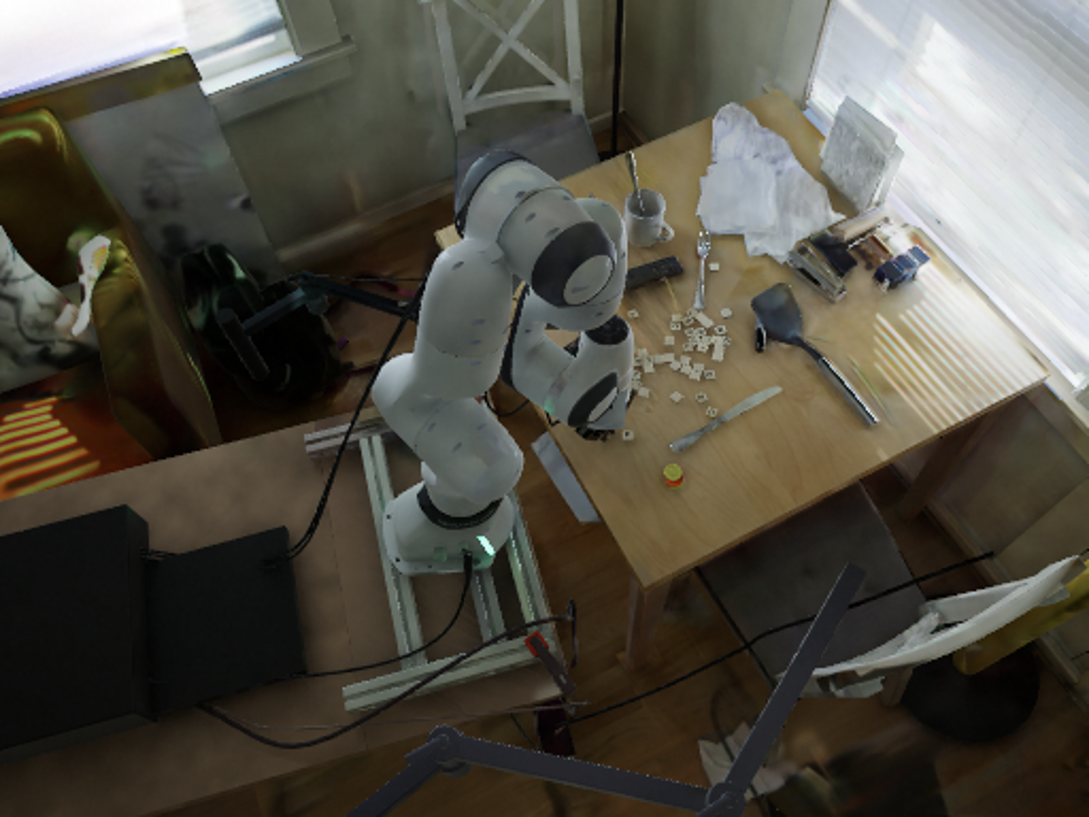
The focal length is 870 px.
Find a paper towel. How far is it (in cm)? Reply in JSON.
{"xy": [736, 201], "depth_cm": 188.3}
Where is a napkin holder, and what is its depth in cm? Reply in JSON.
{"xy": [862, 145], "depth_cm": 177.7}
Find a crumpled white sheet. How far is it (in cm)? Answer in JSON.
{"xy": [743, 141], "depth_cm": 194.8}
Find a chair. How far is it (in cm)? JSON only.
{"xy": [558, 143], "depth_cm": 244.7}
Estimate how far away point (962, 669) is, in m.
2.06
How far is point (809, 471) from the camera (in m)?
1.60
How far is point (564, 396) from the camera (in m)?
1.32
